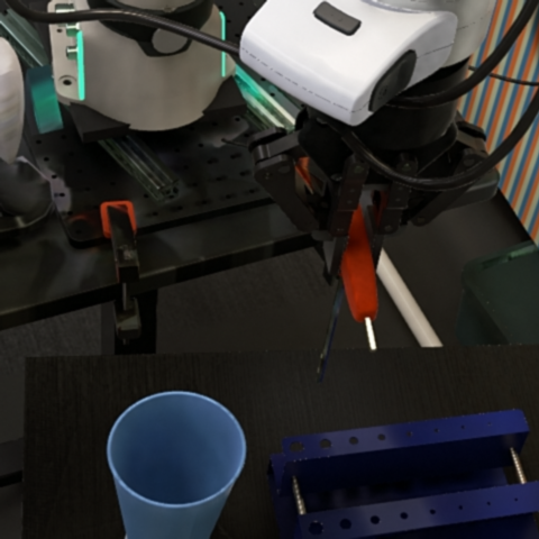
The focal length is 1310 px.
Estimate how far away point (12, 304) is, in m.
1.195
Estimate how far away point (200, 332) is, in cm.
228.3
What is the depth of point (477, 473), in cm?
105.8
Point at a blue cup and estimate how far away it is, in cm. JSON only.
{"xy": [164, 473], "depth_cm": 95.5}
